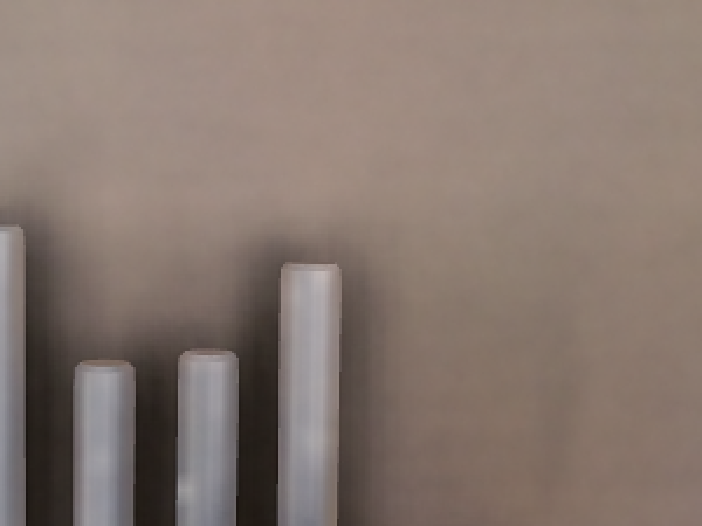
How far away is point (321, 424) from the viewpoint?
11.2cm

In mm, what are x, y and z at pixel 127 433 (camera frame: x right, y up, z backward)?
(-19, -15, -113)

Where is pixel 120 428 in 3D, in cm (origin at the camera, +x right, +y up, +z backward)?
(-2.0, -1.4, -11.2)

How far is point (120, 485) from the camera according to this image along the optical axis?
0.113 meters

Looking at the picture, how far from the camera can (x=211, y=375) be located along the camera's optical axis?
4.40 inches

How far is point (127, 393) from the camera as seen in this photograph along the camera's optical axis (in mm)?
113

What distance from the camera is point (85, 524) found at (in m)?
0.112

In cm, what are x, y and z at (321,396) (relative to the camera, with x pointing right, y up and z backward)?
(-0.2, -1.1, -11.2)

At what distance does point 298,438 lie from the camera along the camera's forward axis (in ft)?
0.368

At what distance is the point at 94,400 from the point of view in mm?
111

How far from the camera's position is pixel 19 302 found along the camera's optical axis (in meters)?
0.112

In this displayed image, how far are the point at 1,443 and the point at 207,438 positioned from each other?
17 mm

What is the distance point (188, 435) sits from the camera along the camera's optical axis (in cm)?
11.2
